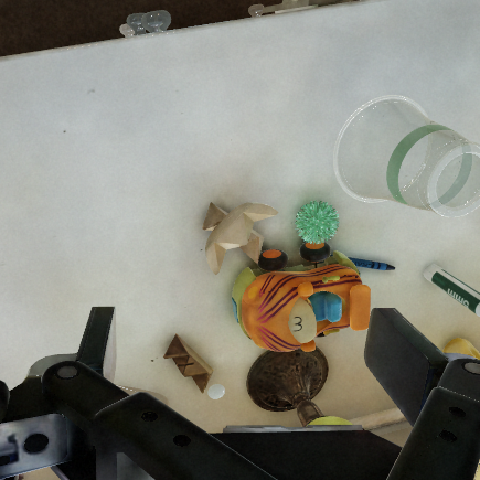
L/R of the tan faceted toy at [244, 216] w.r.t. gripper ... Right.
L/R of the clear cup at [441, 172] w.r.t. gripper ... Right.
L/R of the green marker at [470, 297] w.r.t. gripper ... Right.
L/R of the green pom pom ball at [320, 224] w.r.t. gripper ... Right.
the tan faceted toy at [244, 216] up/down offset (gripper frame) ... Down: 2.4 cm.
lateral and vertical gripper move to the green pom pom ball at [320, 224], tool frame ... Right: 11.2 cm, down: 3.8 cm.
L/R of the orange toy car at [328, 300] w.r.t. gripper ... Right.
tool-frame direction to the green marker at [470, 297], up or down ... Down.
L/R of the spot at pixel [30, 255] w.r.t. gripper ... Left.
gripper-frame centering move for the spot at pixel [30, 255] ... Left: 14.2 cm, down: 6.2 cm.
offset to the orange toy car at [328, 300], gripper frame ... Right: 12.2 cm, down: 10.6 cm, forward: 23.6 cm.
